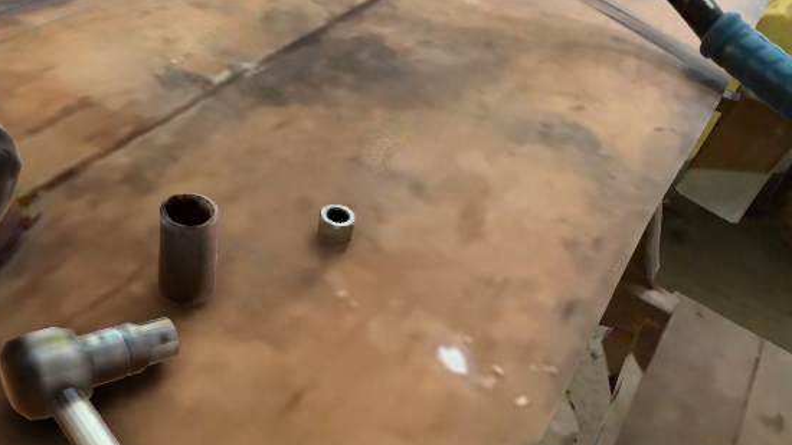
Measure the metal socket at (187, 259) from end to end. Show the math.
Physical size: about 4.2 cm
Edges: (185, 304), (190, 193)
Size in the image = sqrt((190 - 185)^2 + (304 - 193)^2) = 111 px
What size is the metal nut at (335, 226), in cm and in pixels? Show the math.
Physical size: about 1.9 cm
Edges: (335, 204), (335, 246)
Size in the image = 246 - 204 = 42 px
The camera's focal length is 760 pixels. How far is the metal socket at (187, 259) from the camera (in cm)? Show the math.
Depth = focal length * physical size / size in the image = 760 * 4.2 / 111 = 28.8 cm
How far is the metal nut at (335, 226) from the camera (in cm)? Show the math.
Depth = focal length * physical size / size in the image = 760 * 1.9 / 42 = 34.4 cm
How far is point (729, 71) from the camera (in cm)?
49.2
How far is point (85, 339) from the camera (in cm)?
23.9
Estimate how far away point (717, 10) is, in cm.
48.9
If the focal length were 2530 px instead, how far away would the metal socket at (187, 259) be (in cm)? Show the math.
Depth = focal length * physical size / size in the image = 2530 * 4.2 / 111 = 95.7 cm
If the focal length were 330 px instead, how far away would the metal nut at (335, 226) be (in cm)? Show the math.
Depth = focal length * physical size / size in the image = 330 * 1.9 / 42 = 14.9 cm
